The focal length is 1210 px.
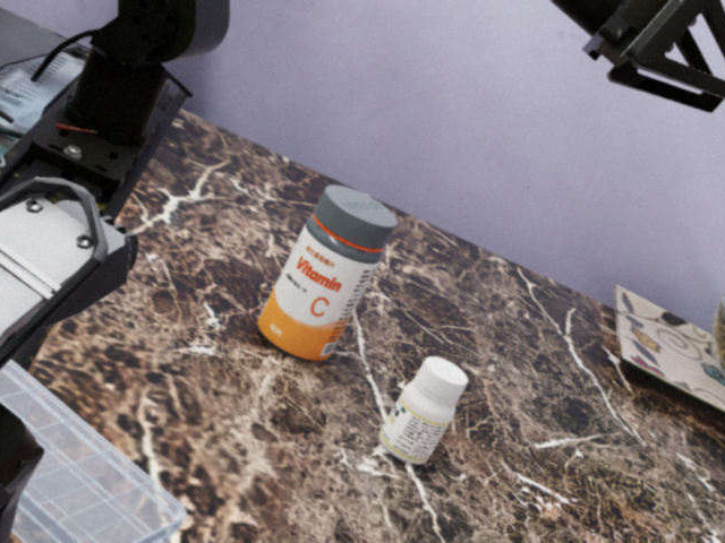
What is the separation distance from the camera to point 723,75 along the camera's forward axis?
3.805ft

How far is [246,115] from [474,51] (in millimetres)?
229

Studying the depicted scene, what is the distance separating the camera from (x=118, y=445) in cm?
59.9

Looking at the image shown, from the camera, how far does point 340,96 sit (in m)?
1.17

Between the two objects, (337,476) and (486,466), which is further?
(486,466)

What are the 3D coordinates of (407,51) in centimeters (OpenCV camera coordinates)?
(4.3, -21.1, 115.5)

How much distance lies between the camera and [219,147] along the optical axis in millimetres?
1068

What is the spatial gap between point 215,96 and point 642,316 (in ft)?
1.52

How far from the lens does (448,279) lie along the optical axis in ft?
3.41

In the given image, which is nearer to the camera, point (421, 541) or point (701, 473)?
point (421, 541)

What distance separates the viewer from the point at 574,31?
1146 millimetres

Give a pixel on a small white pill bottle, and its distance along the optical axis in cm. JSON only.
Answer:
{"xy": [410, 436], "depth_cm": 71.0}

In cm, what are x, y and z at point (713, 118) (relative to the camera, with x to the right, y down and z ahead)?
(34.1, -14.9, 117.6)

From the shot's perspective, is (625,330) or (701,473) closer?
(701,473)

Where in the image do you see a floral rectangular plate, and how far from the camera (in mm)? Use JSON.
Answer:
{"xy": [645, 322], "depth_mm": 1150}

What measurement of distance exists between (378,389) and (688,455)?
0.29 metres

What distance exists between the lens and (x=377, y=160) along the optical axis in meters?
1.20

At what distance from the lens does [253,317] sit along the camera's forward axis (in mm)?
798

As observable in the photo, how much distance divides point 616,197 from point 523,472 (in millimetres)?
496
